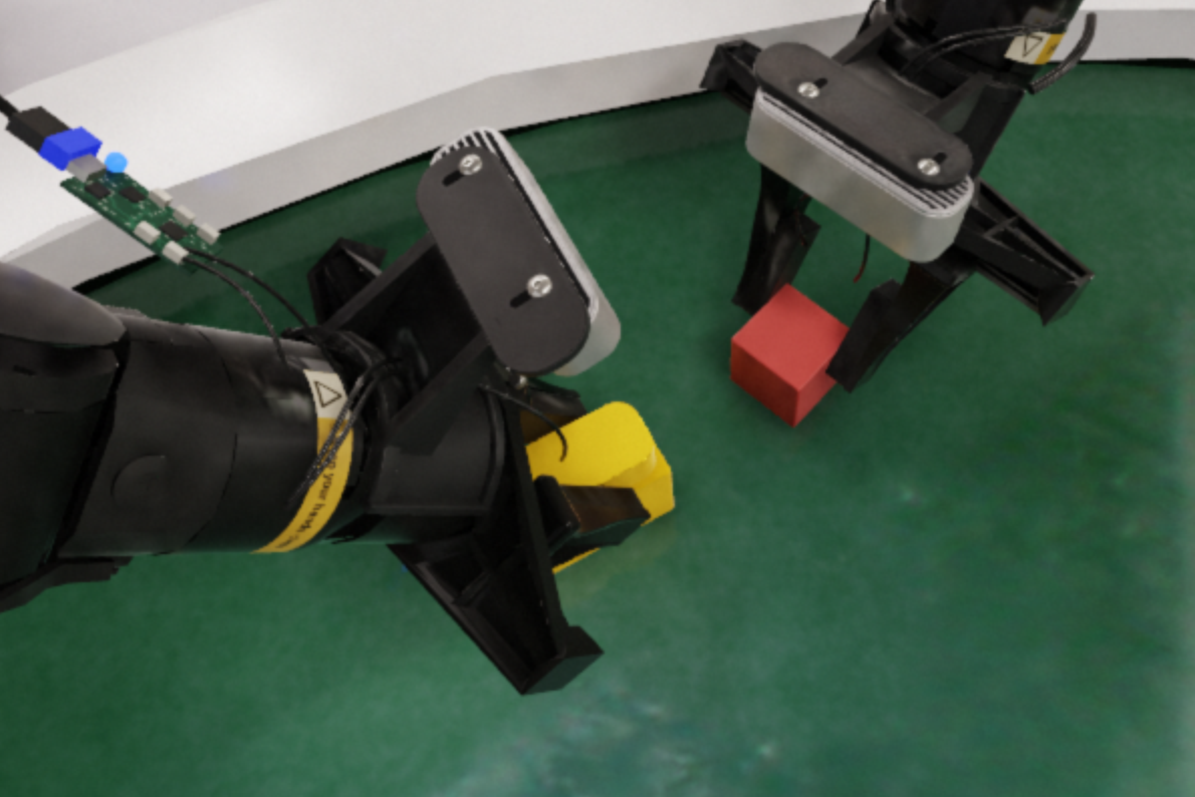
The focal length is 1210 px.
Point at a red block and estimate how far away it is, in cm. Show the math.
Pixel: (782, 330)
Edge pixels: (755, 397), (823, 310)
Size in the image = √((823 − 755)² + (397 − 310)²) = 110 px
True size ≈ 4.7 cm
Distance = focal length × true size / size in the image = 1210 × 4.7 / 110 = 51.7 cm
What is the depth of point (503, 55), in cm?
53.5
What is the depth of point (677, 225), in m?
0.55
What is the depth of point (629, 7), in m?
0.55
